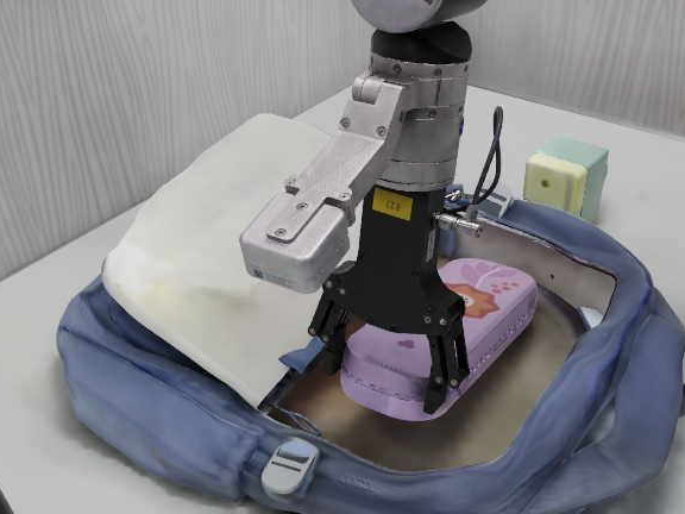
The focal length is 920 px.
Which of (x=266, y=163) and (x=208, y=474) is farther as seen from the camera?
(x=266, y=163)

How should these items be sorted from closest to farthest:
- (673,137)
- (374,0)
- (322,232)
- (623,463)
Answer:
(322,232)
(374,0)
(623,463)
(673,137)

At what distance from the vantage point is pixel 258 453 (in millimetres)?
620

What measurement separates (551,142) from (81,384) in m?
0.50

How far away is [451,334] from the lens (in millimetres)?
564

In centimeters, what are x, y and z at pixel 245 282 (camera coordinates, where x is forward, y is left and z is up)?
(68.2, 7.2, -1.9)

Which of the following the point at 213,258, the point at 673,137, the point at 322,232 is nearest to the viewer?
the point at 322,232

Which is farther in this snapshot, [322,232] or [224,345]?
[224,345]

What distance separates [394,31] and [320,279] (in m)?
0.14

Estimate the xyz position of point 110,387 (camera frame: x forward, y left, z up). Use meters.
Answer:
(0.652, 0.165, -0.093)

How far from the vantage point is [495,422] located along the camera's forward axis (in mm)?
676

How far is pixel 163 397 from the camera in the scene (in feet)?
2.11

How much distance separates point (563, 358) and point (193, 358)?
29.1cm

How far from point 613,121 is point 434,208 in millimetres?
679

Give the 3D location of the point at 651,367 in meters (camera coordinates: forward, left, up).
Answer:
(0.611, -0.202, -0.072)

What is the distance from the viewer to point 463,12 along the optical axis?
0.52 meters

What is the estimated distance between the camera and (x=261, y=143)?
78.6 cm

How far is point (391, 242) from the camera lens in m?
0.56

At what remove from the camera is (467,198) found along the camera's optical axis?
0.85 metres

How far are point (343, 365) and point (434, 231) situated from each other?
12.5 centimetres

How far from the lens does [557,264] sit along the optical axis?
796mm

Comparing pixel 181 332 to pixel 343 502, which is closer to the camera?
pixel 343 502

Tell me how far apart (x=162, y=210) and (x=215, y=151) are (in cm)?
8.4
